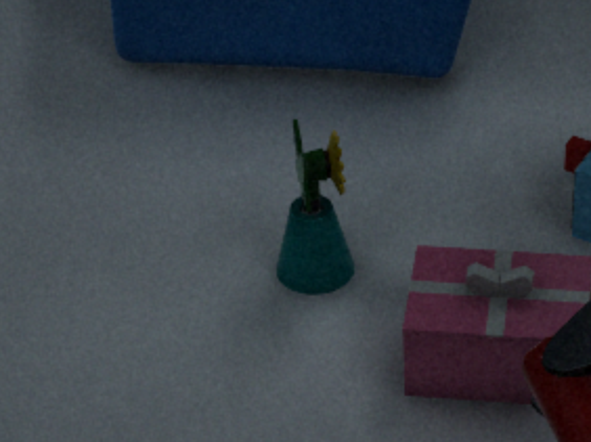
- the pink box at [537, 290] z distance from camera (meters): 1.023
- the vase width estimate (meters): 0.041
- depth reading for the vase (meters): 1.091
